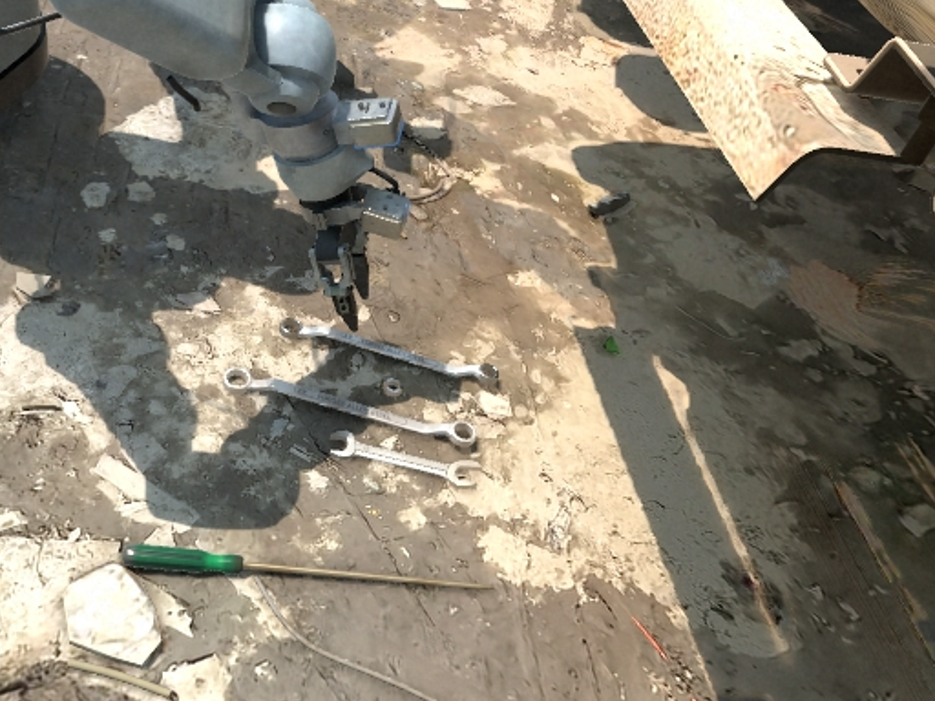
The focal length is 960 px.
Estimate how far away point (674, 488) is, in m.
1.111
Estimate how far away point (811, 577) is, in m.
1.067
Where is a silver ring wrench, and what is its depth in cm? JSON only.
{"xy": [430, 428], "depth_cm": 107.8}
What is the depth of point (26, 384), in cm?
101.0
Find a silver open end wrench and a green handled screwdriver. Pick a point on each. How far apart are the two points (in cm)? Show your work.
Silver open end wrench: at (420, 464), depth ≈ 104.4 cm
Green handled screwdriver: at (143, 552), depth ≈ 88.5 cm
Gap in the image plane ≈ 26.2 cm
Depth gap = 104.4 - 88.5 = 15.9 cm
Distance = sqrt(gap in the image plane^2 + depth gap^2) = sqrt(26.2^2 + 15.9^2) = 30.6 cm
